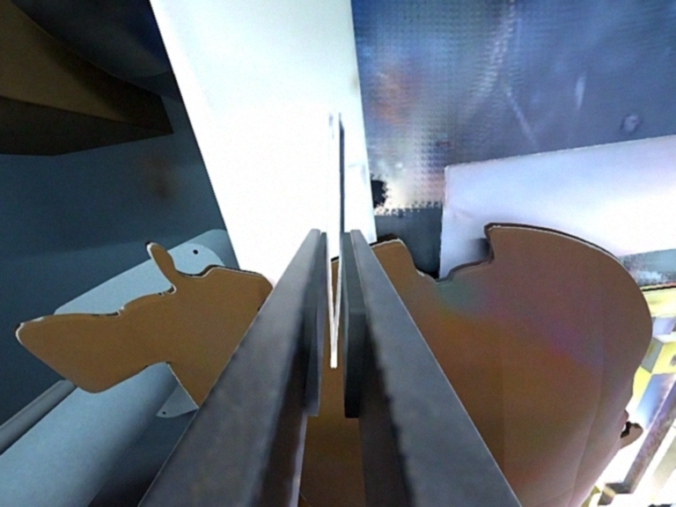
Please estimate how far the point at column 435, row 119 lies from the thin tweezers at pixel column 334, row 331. approximately 15 cm
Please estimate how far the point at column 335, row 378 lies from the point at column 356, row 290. approximately 18 cm
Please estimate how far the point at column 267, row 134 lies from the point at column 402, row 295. approximately 15 cm
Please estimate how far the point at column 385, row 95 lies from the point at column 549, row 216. approximately 15 cm
